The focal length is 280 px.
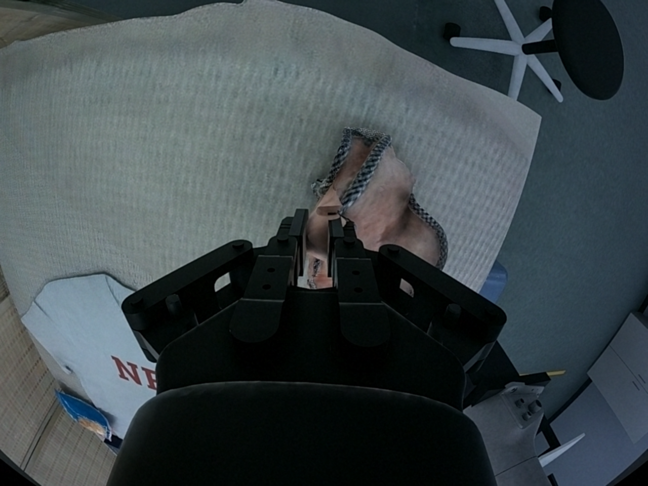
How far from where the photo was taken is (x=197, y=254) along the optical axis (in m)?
0.246

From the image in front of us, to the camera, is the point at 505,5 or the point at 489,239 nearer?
the point at 489,239

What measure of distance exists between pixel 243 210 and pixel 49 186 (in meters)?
0.240

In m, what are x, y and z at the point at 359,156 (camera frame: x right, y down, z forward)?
(0.022, -0.054, 0.168)

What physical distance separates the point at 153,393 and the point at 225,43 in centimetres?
48.2

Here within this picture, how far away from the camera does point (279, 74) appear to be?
0.182m

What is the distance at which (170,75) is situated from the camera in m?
0.172

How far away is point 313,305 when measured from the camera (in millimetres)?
83

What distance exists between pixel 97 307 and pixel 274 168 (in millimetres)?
291

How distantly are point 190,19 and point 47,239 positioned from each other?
0.990 feet

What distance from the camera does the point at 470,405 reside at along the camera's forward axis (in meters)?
0.385

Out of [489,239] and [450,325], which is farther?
[489,239]

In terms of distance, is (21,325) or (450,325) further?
(21,325)

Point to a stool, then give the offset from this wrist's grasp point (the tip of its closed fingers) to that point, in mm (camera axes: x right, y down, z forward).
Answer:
(585,74), offset (661, -415, 230)

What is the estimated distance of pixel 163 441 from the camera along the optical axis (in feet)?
0.078

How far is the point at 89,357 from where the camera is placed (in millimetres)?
316

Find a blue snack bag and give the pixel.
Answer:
[79,411]

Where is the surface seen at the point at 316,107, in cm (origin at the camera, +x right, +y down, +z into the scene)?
(-0.6, -10.3, 19.5)

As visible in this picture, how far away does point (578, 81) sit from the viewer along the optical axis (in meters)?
0.413
